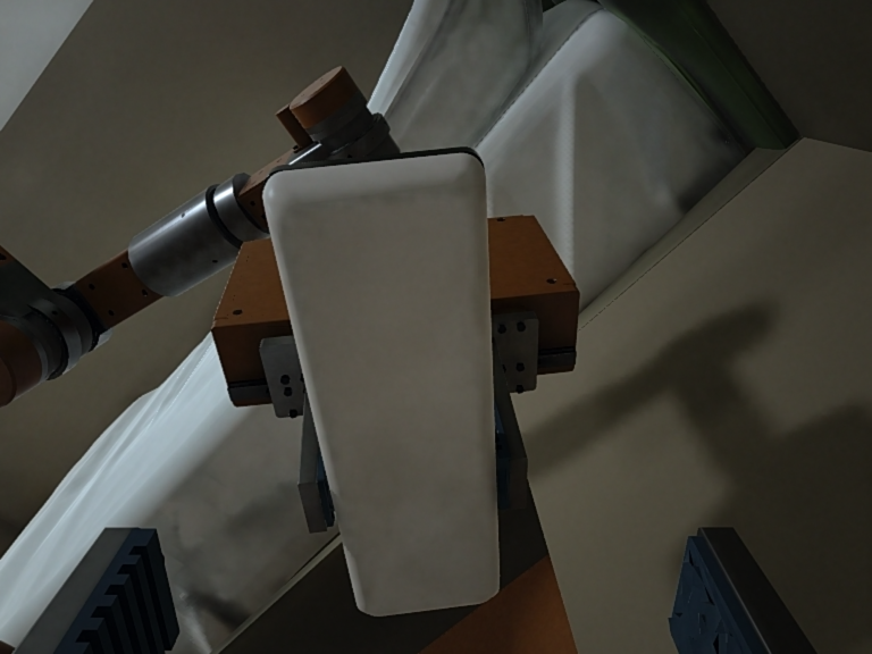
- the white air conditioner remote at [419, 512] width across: 0.052 m.
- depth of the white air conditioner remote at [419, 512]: 0.202 m.
